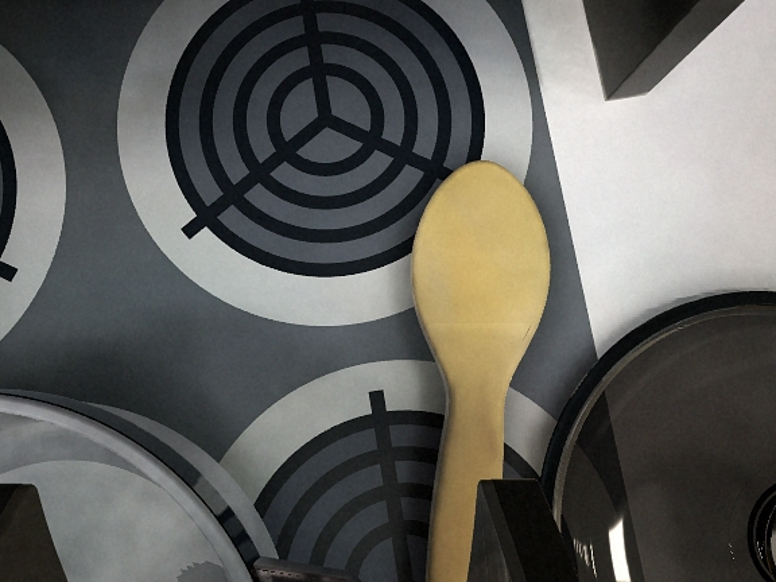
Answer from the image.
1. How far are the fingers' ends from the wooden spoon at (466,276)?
11.4cm away.
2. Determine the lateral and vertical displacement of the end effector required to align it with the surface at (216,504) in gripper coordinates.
It's 1.7cm left and 3.8cm down.
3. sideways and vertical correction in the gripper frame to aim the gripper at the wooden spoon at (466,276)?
You'd move 3.9cm right and 2.6cm down.
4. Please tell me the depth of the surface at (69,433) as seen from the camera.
Maybe 19.2cm.
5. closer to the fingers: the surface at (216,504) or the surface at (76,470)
Should be the surface at (216,504).
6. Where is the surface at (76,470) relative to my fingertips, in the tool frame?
It's 6.3cm left, 6.9cm down and 7.6cm forward.
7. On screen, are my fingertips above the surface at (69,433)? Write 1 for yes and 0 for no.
0.
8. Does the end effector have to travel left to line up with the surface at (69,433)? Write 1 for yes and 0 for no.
1
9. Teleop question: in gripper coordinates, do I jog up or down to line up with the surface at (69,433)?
You'd move down.
